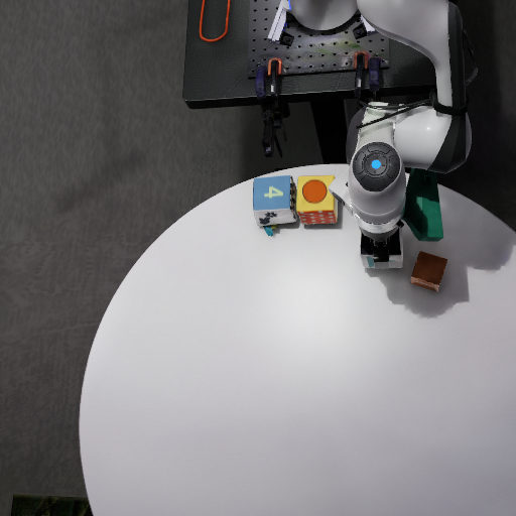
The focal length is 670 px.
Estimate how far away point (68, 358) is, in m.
2.204
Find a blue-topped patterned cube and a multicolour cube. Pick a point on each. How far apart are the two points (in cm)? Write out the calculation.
Blue-topped patterned cube: pixel (274, 192), depth ≈ 132.6 cm
Multicolour cube: pixel (315, 203), depth ≈ 130.6 cm
Gap in the image plane ≈ 8.3 cm
Depth gap = 132.6 - 130.6 = 2.0 cm
Distance = sqrt(gap in the image plane^2 + depth gap^2) = sqrt(8.3^2 + 2.0^2) = 8.5 cm
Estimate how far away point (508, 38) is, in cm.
219.8
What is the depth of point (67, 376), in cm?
218.7
